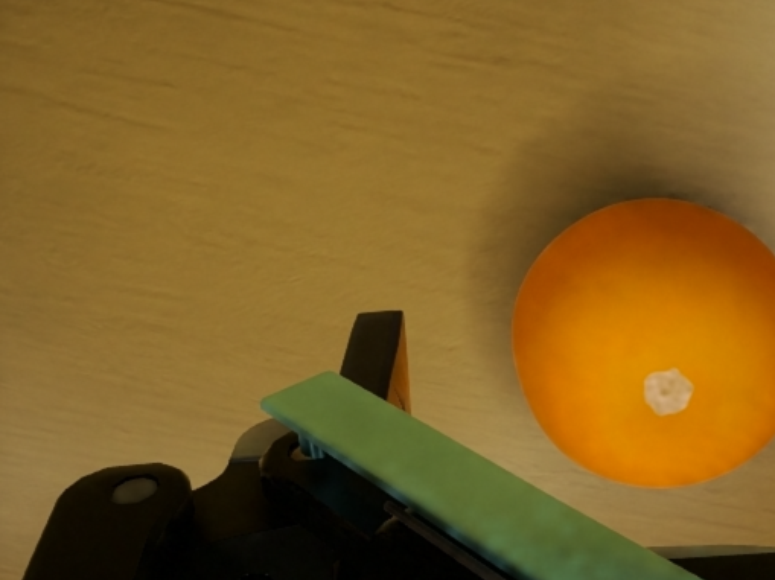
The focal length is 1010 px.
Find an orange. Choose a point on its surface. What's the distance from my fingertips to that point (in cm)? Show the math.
Where the fingertips would meet: pixel (658, 319), depth ≈ 17.2 cm
Orange: pixel (647, 311), depth ≈ 23.4 cm
Forward = object depth - fingertip depth = 23.4 - 17.2 = 6.2 cm
Right of the fingertips ≈ 0.8 cm
Down from the fingertips ≈ 0.2 cm
Distance = sqrt(forward^2 + right^2 + down^2) = sqrt(6.2^2 + 0.8^2 + 0.2^2) = 6.3 cm
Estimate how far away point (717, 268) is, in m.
0.237
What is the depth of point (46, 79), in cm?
27.0
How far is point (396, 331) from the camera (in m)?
0.147
